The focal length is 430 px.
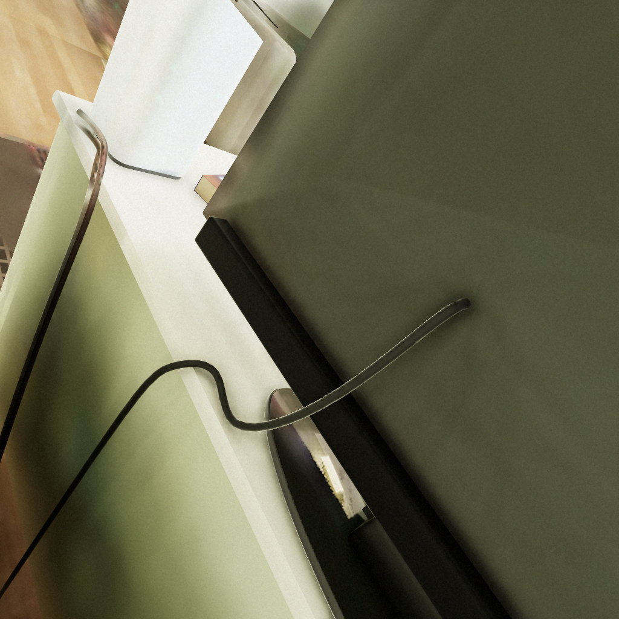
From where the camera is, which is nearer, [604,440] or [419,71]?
[604,440]

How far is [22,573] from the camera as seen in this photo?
69.1cm

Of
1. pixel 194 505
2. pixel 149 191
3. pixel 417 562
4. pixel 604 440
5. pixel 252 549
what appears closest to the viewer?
pixel 604 440

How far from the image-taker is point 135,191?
1.524ft

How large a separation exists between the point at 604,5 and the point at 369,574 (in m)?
0.34

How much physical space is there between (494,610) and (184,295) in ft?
1.05

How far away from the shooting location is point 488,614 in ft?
0.81

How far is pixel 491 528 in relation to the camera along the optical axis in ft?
0.84

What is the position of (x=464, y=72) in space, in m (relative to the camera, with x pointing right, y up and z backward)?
(0.083, 0.126, -0.232)

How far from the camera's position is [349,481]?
339mm

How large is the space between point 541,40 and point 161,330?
321mm

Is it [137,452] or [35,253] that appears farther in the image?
[35,253]

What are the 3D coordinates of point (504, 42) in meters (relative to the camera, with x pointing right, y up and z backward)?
(0.098, 0.135, -0.220)

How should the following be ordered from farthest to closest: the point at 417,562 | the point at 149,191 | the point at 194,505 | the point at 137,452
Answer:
the point at 149,191
the point at 137,452
the point at 194,505
the point at 417,562

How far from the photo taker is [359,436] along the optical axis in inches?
11.49

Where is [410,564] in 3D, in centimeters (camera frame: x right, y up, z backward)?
(6.3, -15.9, -27.1)

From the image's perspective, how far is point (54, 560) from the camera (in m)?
0.53

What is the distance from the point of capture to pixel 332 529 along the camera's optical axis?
0.30 metres

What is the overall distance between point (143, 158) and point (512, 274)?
0.42 m

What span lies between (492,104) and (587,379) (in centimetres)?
14.3

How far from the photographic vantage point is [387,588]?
0.923 ft

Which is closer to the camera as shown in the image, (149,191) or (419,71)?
(419,71)
